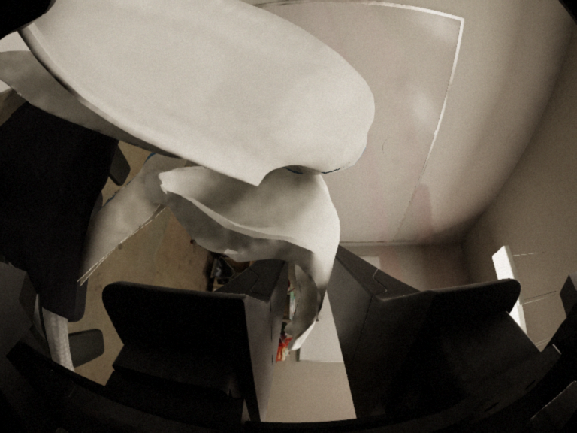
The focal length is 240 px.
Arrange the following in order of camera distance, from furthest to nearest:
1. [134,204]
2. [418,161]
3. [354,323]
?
[418,161]
[134,204]
[354,323]

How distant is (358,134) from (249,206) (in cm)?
4.2

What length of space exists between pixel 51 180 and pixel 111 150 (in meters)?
0.063

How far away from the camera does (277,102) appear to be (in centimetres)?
2.9

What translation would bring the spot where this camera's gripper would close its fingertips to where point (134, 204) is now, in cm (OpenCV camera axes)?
(-12.3, -2.5, 5.0)

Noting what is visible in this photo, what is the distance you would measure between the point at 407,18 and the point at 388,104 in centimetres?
58.0

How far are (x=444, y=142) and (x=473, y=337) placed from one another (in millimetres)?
1969

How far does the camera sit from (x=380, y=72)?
120.3 cm

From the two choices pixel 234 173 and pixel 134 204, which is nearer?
pixel 234 173

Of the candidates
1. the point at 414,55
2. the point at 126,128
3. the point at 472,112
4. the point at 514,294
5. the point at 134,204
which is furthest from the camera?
the point at 472,112

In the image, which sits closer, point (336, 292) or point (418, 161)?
point (336, 292)

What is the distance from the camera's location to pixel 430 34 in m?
0.938

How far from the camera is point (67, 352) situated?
0.112 m

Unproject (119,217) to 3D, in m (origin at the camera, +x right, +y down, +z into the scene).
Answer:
(-0.127, 0.001, 0.153)

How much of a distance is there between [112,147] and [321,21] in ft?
4.331

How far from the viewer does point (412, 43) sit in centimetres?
101.1

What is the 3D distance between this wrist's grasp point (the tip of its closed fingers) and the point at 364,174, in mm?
1914

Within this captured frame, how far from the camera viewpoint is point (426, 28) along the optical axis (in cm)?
91.6

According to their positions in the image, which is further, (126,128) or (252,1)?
(252,1)

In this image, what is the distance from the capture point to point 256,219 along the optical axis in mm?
63

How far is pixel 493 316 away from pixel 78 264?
8.72 inches

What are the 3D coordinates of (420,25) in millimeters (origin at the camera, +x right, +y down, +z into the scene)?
(722, -1047, 911)

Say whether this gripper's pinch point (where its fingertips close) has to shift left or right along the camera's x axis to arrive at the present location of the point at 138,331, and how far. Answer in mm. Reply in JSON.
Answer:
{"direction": "left", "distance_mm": 35}

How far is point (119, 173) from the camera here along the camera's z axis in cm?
64.6

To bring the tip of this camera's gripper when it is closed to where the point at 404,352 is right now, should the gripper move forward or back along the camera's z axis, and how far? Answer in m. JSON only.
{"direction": "back", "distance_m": 0.069}

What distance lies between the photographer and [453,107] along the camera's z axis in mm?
1288

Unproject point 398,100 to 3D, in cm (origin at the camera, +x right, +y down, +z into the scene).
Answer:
(70.2, -74.0, 133.1)
